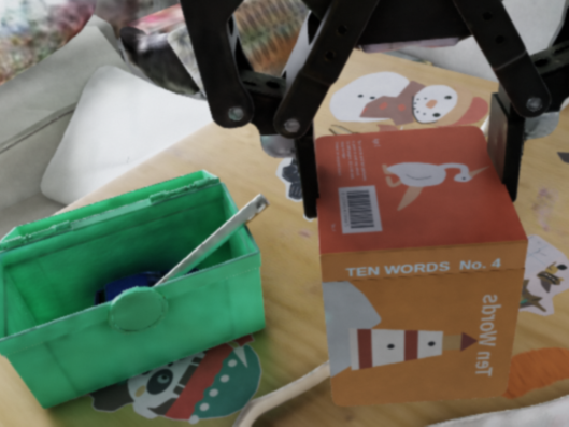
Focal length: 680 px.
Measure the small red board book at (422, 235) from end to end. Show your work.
True span ≈ 10.8 cm
Opposite edges: (416, 129), (433, 401)
Apparent span = sqrt((433 - 416)^2 + (401 - 129)^2) = 273 px
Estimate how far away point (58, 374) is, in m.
0.36
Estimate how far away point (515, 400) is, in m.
0.34
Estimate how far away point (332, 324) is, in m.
0.24
